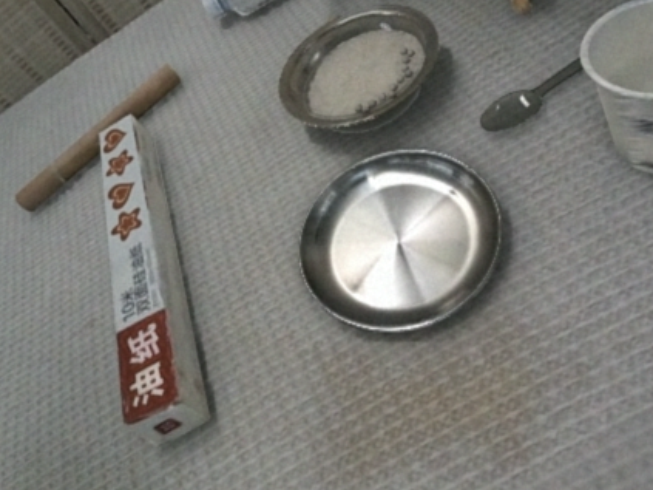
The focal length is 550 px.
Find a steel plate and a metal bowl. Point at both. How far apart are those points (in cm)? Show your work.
Steel plate: pixel (433, 226), depth ≈ 38.0 cm
Metal bowl: pixel (405, 17), depth ≈ 46.4 cm
Difference in the image plane ≈ 16.6 cm
Depth difference = 46.4 - 38.0 = 8.4 cm
Total distance = √(difference in the image plane² + depth difference²) = √(16.6² + 8.4²) = 18.6 cm
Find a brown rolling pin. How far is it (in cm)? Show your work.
Pixel: (33, 198)
Edge pixels: (20, 206), (175, 71)
Span in pixels = √((175 - 20)² + (206 - 71)²) = 206 px
Actual span ≈ 22.5 cm
Depth = focal length · actual span / span in pixels = 550 · 22.5 / 206 = 60.1 cm
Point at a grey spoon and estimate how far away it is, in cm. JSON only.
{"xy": [531, 102], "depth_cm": 39.8}
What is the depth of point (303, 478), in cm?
32.5
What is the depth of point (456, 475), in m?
0.291
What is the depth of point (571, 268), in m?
0.324
